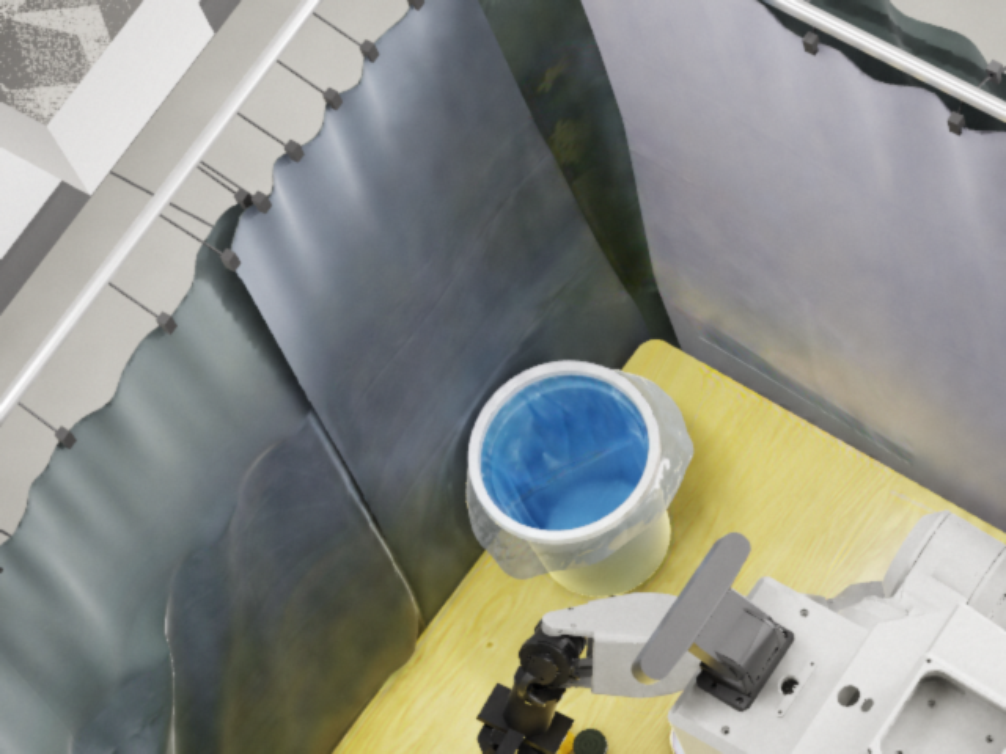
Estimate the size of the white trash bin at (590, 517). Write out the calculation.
True size ~ 26.2 cm
Edge pixels: (550, 573), (601, 366)
Size in pixels = sqrt((601 - 550)**2 + (573 - 366)**2) = 213 px
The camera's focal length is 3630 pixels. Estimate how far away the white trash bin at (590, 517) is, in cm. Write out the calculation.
Distance = focal length * true size / size in pixels = 3630 * 26.2 / 213 = 446.5 cm
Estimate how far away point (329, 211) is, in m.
3.87
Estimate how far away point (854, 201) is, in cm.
397.7
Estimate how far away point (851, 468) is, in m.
4.56
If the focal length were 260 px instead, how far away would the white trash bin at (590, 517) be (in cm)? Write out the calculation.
Distance = focal length * true size / size in pixels = 260 * 26.2 / 213 = 32.0 cm
